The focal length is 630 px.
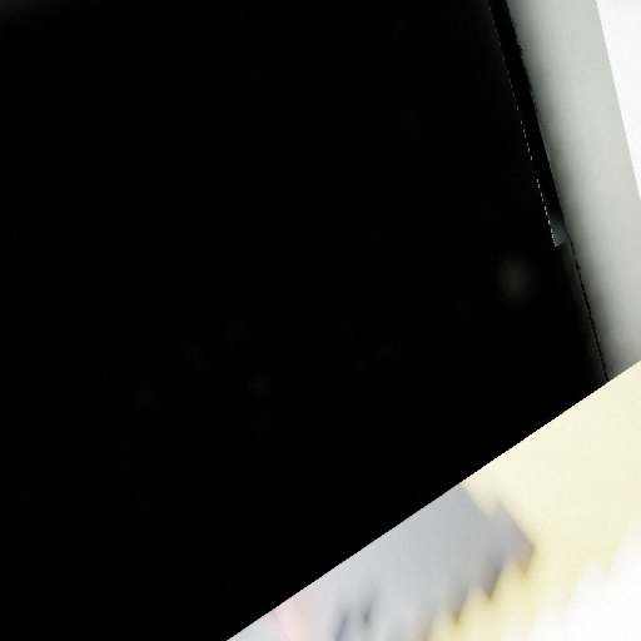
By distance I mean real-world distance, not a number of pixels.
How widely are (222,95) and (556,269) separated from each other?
181.0 centimetres

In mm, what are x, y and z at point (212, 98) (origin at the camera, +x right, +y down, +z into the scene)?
(-401, -824, 2334)

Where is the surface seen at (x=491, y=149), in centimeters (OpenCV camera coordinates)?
(77.2, -77.2, 284.6)

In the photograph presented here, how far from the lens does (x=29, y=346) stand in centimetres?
223.2

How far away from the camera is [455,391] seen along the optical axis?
9.822 ft

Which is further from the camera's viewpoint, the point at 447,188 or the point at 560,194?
the point at 560,194

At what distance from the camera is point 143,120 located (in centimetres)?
225.4

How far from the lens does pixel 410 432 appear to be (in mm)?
2932

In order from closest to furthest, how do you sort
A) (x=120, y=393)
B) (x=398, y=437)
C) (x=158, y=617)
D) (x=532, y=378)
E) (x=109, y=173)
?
(x=109, y=173), (x=120, y=393), (x=158, y=617), (x=398, y=437), (x=532, y=378)

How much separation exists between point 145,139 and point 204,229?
383mm

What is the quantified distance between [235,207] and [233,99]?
1.306 ft

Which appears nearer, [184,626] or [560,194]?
[184,626]

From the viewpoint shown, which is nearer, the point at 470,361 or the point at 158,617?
the point at 158,617

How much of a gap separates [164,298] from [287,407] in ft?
2.281

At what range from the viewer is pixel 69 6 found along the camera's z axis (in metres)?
2.105

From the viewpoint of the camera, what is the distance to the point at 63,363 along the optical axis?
2.286 metres

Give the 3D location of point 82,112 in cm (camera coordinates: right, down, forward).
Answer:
(-82.3, -71.9, 217.3)

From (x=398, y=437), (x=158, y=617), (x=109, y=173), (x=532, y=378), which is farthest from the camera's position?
(x=532, y=378)

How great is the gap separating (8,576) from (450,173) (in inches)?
94.48

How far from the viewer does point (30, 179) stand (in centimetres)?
214.6

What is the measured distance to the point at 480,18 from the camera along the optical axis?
2712 mm

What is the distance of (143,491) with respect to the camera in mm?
2483

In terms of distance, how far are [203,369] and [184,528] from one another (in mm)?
668
